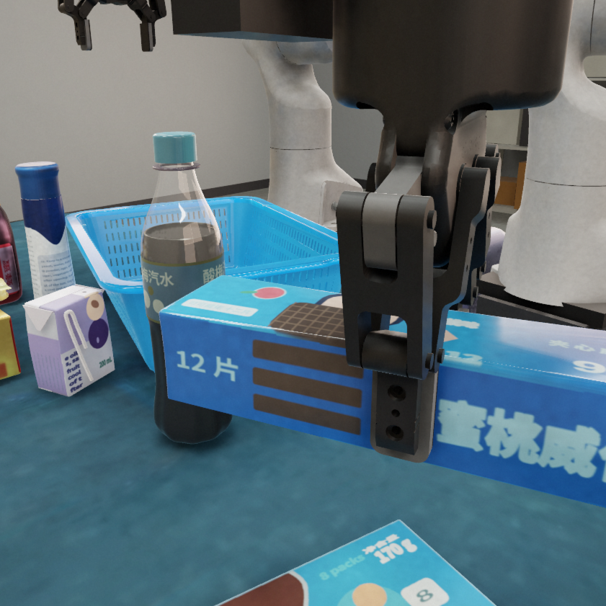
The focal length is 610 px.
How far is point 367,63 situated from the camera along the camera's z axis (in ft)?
0.602

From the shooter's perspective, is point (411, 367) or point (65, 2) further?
point (65, 2)

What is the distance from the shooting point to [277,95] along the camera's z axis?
103.4cm

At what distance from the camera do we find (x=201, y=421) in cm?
46.8

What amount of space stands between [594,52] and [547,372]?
0.609 metres

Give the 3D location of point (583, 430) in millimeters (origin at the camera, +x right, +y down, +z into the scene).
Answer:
(91, 41, 203)

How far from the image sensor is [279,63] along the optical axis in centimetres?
103.6

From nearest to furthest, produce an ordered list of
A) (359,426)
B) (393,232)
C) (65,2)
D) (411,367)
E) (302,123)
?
(393,232)
(411,367)
(359,426)
(65,2)
(302,123)

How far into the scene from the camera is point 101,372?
0.587 m

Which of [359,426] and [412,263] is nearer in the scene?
[412,263]

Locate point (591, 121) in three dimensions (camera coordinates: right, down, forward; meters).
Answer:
(0.313, -0.197, 0.674)

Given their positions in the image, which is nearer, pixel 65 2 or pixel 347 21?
pixel 347 21

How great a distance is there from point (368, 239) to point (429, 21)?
6.3cm

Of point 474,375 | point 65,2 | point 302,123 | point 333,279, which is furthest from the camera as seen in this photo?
point 302,123

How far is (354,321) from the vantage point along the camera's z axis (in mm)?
185

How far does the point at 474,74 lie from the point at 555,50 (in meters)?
0.029

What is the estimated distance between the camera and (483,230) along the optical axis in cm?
23.5

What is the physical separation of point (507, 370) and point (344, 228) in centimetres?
8.4

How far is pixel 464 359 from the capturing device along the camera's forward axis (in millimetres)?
217

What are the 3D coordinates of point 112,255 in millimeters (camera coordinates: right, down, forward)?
(-258, -64, 820)

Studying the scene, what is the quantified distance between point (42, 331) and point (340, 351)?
15.47 inches

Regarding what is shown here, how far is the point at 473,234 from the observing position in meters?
0.206
